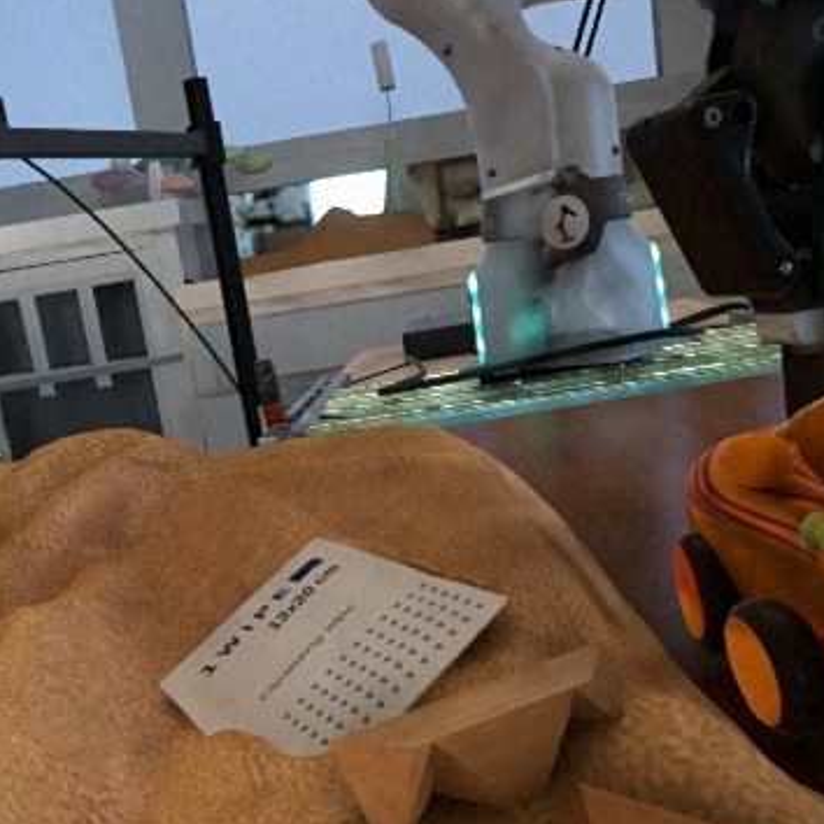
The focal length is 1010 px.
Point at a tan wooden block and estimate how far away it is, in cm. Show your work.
Pixel: (494, 753)
Endpoints: (358, 803), (618, 695)
Apparent size = √((618 − 358)² + (803 − 695)²) = 282 px
True size ≈ 5.4 cm
Depth = focal length × true size / apparent size = 1010 × 5.4 / 282 = 19.3 cm
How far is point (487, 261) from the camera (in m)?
0.811
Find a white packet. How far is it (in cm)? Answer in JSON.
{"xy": [331, 620], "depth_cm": 25.9}
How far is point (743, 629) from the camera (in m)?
0.211
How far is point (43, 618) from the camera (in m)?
0.288
